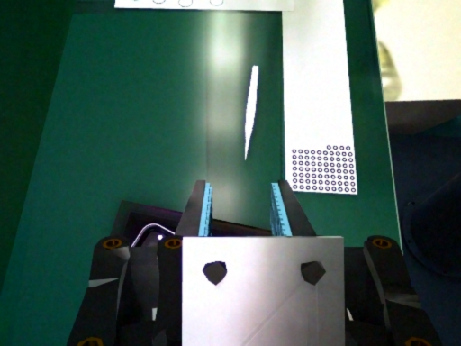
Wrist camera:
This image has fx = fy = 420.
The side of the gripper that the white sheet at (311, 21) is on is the right.
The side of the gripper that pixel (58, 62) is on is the left.
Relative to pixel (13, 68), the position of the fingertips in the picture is lower.
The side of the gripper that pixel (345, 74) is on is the right.
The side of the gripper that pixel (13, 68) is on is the left.
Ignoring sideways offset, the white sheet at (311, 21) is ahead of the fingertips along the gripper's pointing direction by 36.7 cm.
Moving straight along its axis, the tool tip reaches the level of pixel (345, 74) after 31.1 cm.
